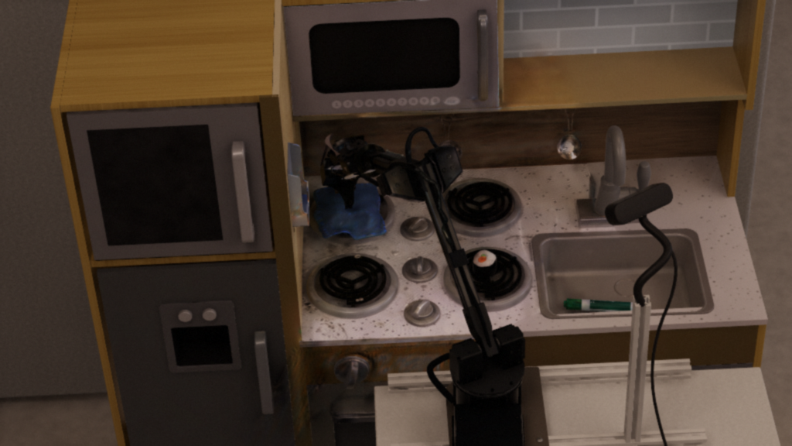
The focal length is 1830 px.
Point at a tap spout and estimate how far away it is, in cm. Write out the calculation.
Pixel: (614, 144)
Opposite edges: (614, 125), (614, 185)
Size in pixels = 185 - 125 = 60 px
True size ≈ 8.9 cm
Depth = focal length × true size / size in pixels = 1830 × 8.9 / 60 = 271.4 cm
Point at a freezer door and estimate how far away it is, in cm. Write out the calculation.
Pixel: (176, 188)
Opposite edges: (79, 186), (265, 176)
Size in pixels = √((265 - 79)² + (186 - 176)²) = 186 px
True size ≈ 25.2 cm
Depth = focal length × true size / size in pixels = 1830 × 25.2 / 186 = 247.9 cm
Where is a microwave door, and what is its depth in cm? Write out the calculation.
Pixel: (449, 49)
Opposite edges: (288, 60), (497, 51)
Size in pixels = √((497 - 288)² + (60 - 51)²) = 209 px
True size ≈ 30.3 cm
Depth = focal length × true size / size in pixels = 1830 × 30.3 / 209 = 265.3 cm
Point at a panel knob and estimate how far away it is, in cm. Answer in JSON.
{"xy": [344, 368], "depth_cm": 272.0}
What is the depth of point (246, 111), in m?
2.408
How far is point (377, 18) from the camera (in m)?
2.594
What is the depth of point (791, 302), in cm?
358.3
